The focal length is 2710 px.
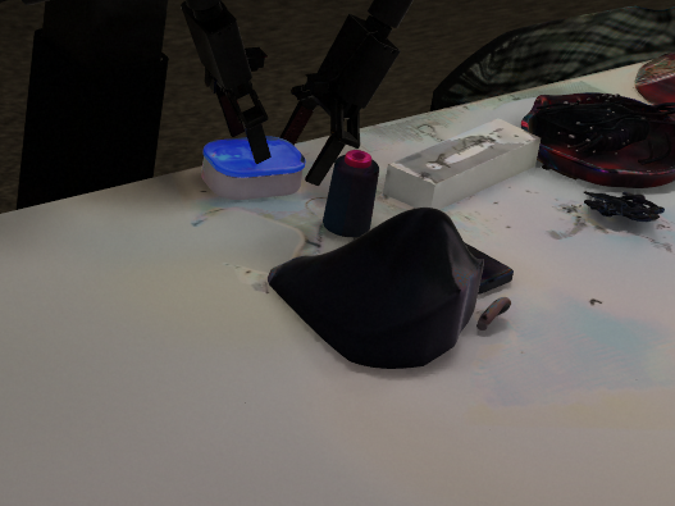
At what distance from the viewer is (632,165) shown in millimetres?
3902

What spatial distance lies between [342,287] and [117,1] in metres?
0.795

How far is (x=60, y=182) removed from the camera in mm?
4102

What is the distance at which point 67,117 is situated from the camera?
4.051 metres

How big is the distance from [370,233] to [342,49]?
0.326 meters

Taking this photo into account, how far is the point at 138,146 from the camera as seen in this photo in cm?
412.4

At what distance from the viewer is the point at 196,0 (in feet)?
11.408

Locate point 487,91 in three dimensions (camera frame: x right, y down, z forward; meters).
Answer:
(0.259, -0.279, 4.676)

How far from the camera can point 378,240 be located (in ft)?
11.261

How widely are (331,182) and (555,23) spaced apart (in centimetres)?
127.9

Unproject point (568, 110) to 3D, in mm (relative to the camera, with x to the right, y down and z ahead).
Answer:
(336, -207, 3943)

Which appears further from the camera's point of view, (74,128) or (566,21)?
(566,21)

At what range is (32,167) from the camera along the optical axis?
4.168m

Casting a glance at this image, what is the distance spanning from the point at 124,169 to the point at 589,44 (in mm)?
915

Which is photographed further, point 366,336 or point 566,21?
point 566,21

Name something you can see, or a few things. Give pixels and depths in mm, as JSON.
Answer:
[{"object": "blue-lidded box", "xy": [249, 190], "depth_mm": 3633}, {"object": "long white box", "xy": [434, 186], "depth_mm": 3666}, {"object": "black yarn cone", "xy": [345, 182], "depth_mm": 3557}, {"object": "black bag", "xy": [404, 274], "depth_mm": 3363}]

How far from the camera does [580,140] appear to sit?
3920 millimetres

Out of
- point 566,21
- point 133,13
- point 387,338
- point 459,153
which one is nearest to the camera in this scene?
point 387,338
